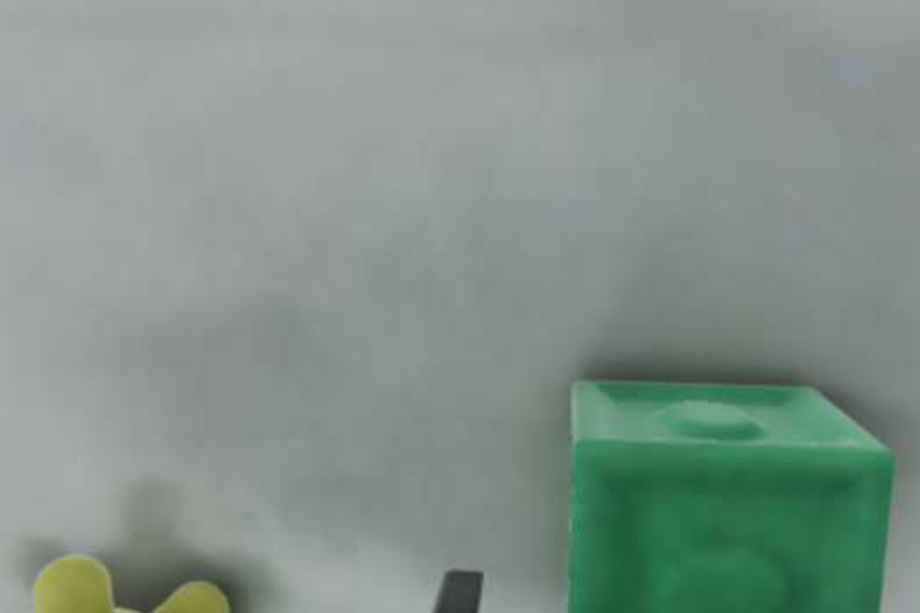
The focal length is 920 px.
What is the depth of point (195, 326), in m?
0.213
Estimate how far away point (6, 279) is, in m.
0.213
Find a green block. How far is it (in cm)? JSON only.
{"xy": [763, 608], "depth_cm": 16.2}
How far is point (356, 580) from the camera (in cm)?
22.3
